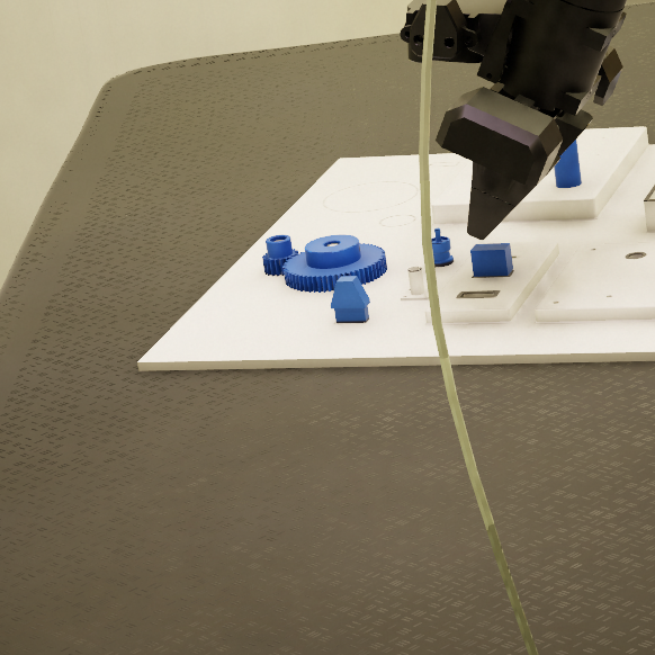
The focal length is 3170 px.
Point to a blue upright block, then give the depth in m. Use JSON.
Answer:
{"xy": [352, 293], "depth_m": 1.830}

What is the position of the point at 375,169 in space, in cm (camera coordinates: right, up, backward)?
(3.2, 10.6, -212.9)

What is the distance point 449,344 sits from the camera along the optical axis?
5.843ft

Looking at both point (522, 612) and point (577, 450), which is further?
point (577, 450)

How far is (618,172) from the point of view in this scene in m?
2.01

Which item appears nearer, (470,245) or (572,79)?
(572,79)

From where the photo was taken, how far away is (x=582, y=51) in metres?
1.77

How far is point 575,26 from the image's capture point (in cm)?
176.4

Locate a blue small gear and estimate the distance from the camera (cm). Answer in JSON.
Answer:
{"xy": [280, 248], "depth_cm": 193.8}

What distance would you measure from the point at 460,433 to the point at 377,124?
111.2 centimetres

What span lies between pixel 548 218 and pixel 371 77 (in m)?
0.44

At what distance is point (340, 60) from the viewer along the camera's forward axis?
2.44 m

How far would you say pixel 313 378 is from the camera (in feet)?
5.83

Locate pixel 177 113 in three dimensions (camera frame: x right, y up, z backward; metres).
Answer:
(-0.112, 0.160, -2.362)

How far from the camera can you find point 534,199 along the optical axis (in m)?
1.97

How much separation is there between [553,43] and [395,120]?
1.620 ft

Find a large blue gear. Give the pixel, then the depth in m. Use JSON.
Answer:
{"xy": [315, 276], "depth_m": 1.899}

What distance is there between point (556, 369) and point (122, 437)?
24.0cm

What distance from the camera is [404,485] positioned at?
5.279ft

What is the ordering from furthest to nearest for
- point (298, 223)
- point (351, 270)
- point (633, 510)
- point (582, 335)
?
point (298, 223) → point (351, 270) → point (582, 335) → point (633, 510)
